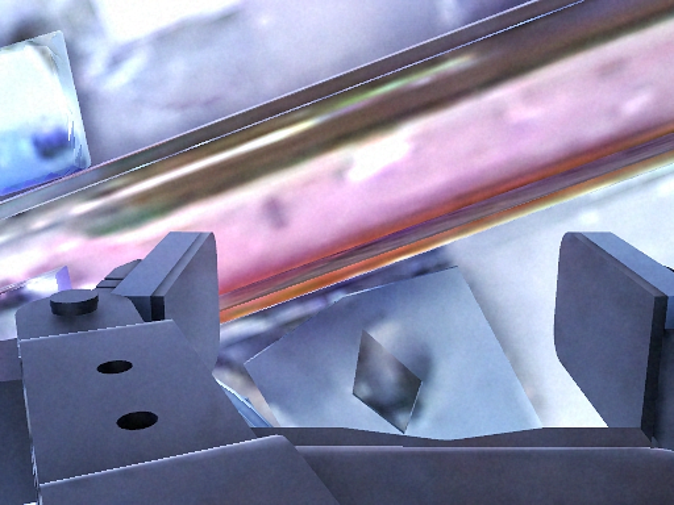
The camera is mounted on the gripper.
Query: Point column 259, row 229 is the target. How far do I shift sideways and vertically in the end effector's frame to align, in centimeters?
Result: left 3.3, down 1.6
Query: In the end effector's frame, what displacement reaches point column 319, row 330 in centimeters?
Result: left 1.4, down 5.1, forward 11.9
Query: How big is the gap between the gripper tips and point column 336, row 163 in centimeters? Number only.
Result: 11.8
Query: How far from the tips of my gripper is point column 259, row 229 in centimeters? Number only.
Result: 12.3
